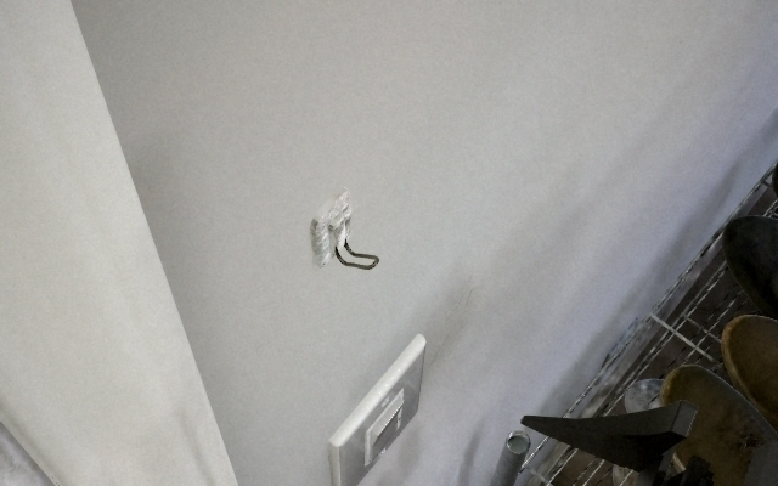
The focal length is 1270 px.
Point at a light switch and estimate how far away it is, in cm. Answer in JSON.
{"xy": [340, 453], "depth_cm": 69.4}
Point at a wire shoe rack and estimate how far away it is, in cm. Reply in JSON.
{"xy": [623, 346], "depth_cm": 148.5}
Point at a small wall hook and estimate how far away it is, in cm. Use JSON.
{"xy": [334, 227], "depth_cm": 46.2}
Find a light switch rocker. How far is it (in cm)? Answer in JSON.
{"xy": [389, 419], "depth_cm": 71.8}
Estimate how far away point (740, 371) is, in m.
1.435
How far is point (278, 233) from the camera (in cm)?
43.5
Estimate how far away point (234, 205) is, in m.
0.389
